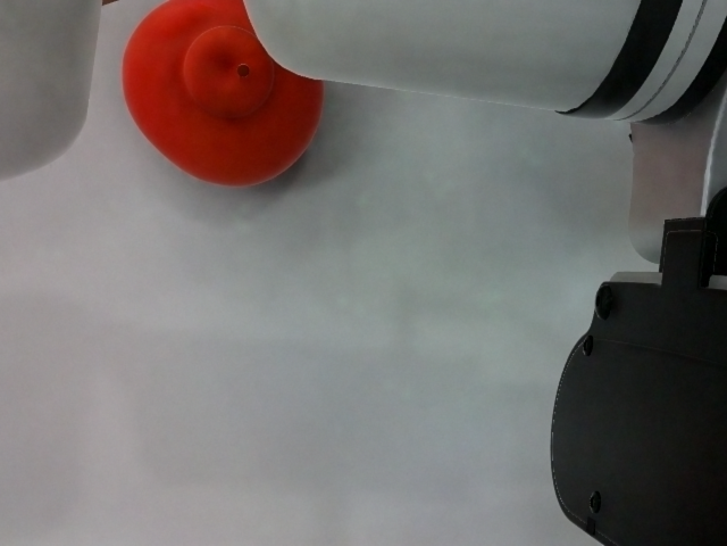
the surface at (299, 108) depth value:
0.41 meters
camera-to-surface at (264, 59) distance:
0.39 meters
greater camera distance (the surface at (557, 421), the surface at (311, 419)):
The surface at (311, 419)
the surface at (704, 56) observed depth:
0.15 meters
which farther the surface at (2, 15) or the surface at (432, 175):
The surface at (432, 175)
